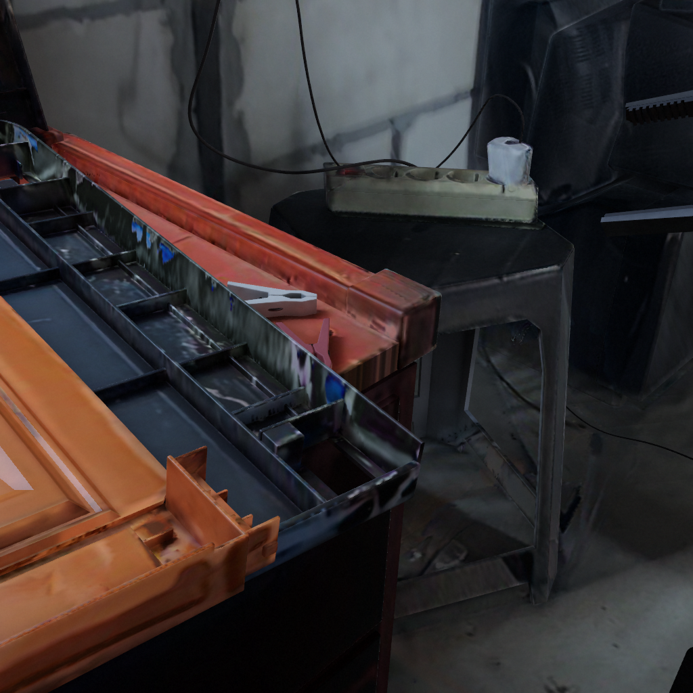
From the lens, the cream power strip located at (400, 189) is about 103 cm away.
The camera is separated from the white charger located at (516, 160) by 100 cm.
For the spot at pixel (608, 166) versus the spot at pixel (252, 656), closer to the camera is the spot at pixel (252, 656).
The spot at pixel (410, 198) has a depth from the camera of 103 cm.
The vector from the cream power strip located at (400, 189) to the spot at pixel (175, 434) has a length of 66 cm.
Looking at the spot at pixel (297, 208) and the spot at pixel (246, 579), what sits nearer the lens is the spot at pixel (246, 579).
